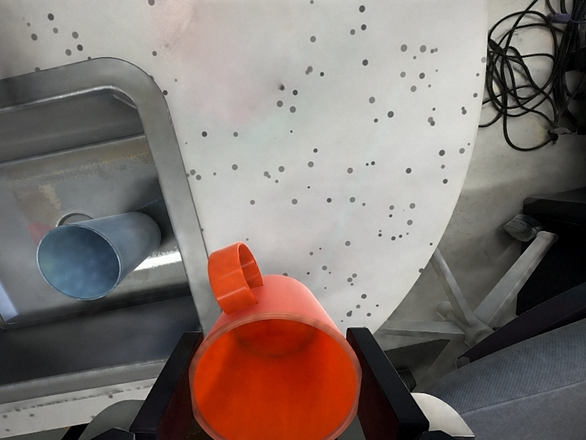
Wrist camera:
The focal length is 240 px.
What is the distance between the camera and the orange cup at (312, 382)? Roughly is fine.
Depth: 10 cm.
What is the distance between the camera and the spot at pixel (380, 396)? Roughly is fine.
Depth: 7 cm.
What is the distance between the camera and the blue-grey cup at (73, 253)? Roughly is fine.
Depth: 15 cm.
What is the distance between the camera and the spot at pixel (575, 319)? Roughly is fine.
Depth: 41 cm.
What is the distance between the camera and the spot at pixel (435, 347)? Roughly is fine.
Depth: 86 cm.
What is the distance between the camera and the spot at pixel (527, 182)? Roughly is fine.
Depth: 76 cm.
